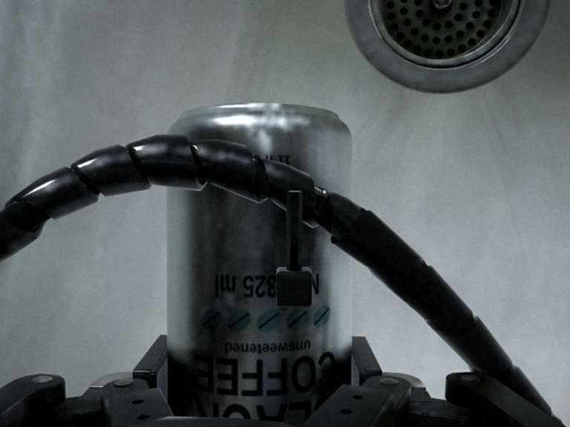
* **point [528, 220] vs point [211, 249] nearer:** point [211, 249]
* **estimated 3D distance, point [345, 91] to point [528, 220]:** 0.131 m
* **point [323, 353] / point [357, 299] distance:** 0.189 m
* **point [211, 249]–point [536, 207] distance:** 0.240 m
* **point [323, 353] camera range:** 0.157 m
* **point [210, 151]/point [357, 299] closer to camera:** point [210, 151]
